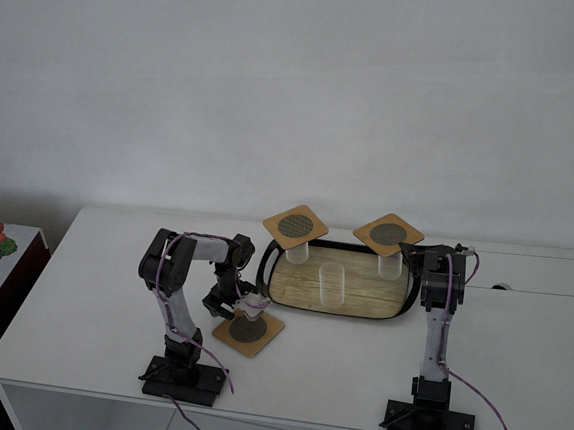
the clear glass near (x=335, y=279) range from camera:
7 ft
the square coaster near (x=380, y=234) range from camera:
7 ft
